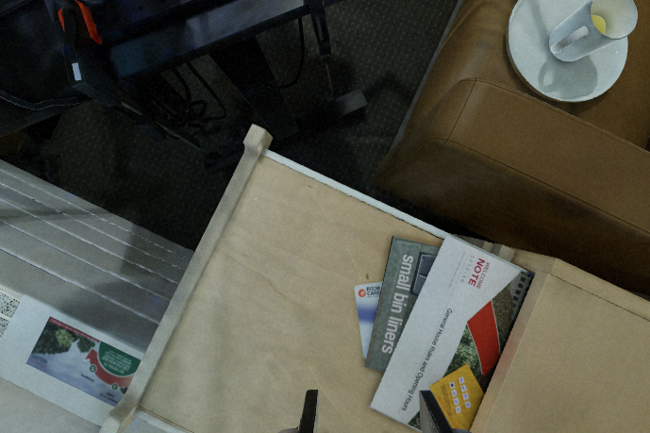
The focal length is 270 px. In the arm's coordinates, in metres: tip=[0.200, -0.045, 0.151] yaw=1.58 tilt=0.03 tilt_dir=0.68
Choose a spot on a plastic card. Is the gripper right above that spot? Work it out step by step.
Plastic card: pixel (368, 303)
Where the gripper would land: (352, 304)
Gap right in the picture ≈ 0.019 m
Gap up in the picture ≈ 0.002 m
Picture right, in the arm's axes = (cos(yaw), sin(yaw)) = (cos(1.58), sin(1.58)) = (-0.009, 1.000)
Picture up, in the arm's axes = (-sin(yaw), cos(yaw)) = (-1.000, -0.009)
Move = gap right × picture right + gap up × picture up = 0.019 × (-0.009, 1.000) + 0.002 × (-1.000, -0.009) = (-0.002, 0.019) m
Goal = tip + move = (0.200, -0.045) + (-0.002, 0.019) = (0.198, -0.026) m
Length of the move = √((-0.002)² + 0.019²) = 0.019 m
Lined up (within 0.02 m)? 0.019 < 0.02, so yes
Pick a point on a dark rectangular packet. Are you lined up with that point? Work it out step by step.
Dark rectangular packet: pixel (404, 268)
Where the gripper would land: (352, 304)
Gap right in the picture ≈ 0.062 m
Gap up in the picture ≈ 0.043 m
Picture right, in the arm's axes = (cos(yaw), sin(yaw)) = (cos(1.58), sin(1.58)) = (-0.009, 1.000)
Picture up, in the arm's axes = (-sin(yaw), cos(yaw)) = (-1.000, -0.009)
Move = gap right × picture right + gap up × picture up = 0.062 × (-0.009, 1.000) + 0.043 × (-1.000, -0.009) = (-0.044, 0.062) m
Goal = tip + move = (0.200, -0.045) + (-0.044, 0.062) = (0.156, 0.017) m
Length of the move = √((-0.044)² + 0.062²) = 0.076 m
Lined up (within 0.02 m)? 0.076 ≥ 0.02, so no
